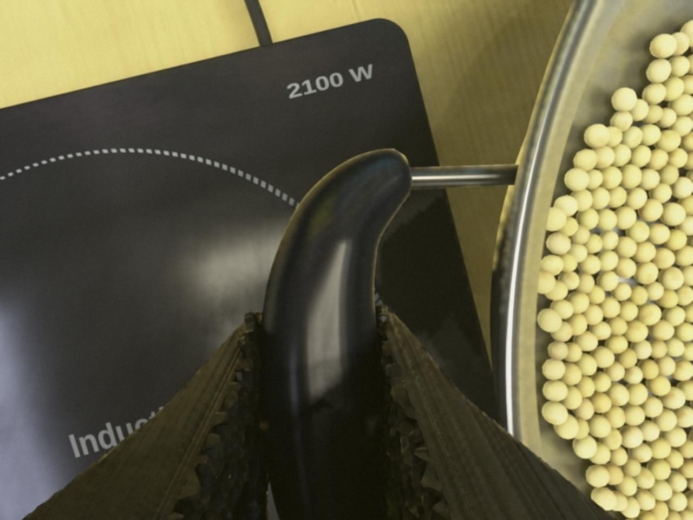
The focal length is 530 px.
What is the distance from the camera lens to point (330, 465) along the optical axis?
0.082 metres

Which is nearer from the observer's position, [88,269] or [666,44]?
[666,44]

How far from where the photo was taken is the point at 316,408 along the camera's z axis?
0.267 feet

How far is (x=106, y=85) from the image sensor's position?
0.639 ft

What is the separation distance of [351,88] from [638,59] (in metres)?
0.096

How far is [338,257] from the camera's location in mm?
82

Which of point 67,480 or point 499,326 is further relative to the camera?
point 67,480

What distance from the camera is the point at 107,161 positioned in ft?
0.644

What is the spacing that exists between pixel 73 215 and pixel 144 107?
47mm

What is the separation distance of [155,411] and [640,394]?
168 millimetres

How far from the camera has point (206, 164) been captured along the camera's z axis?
0.657 ft

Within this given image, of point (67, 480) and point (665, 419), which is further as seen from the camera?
point (67, 480)

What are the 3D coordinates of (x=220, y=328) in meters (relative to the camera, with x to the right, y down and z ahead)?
(-0.048, 0.026, 0.204)

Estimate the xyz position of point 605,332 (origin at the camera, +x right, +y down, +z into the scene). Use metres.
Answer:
(0.079, 0.022, 0.162)

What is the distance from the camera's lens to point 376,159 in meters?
0.087

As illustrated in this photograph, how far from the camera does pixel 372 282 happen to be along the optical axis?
0.087 metres

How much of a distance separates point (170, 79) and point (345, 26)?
68 mm
